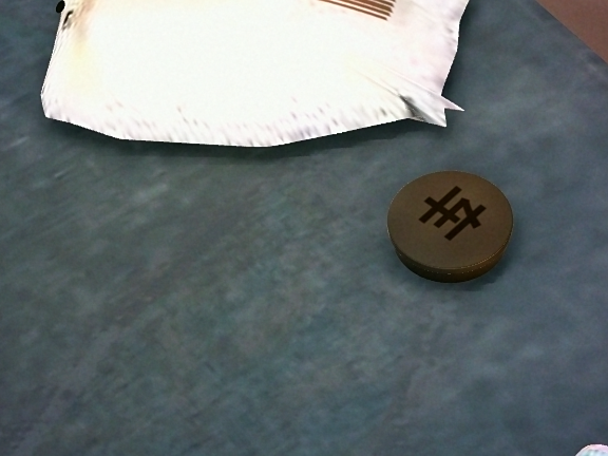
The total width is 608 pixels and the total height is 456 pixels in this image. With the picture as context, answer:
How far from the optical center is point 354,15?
0.942 m

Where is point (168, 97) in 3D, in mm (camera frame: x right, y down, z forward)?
(-60, -58, 924)

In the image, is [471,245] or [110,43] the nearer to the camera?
[471,245]

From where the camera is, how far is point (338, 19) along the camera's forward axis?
3.083 feet

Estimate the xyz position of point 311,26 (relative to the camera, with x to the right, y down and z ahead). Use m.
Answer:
(0.004, -0.090, 0.936)

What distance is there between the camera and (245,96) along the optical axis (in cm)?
92.2

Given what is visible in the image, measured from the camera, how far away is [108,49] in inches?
36.90

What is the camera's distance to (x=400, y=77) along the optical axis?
0.926 metres

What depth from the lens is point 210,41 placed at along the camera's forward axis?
3.058ft

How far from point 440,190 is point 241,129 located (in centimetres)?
9.5

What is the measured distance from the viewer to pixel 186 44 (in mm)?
932

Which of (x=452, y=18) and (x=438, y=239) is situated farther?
(x=452, y=18)

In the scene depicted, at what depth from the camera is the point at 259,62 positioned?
0.927 metres

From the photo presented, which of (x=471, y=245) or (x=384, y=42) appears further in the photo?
(x=384, y=42)

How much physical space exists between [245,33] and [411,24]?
7.6cm

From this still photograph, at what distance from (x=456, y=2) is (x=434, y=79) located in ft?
0.156

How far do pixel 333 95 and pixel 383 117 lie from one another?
0.024 m
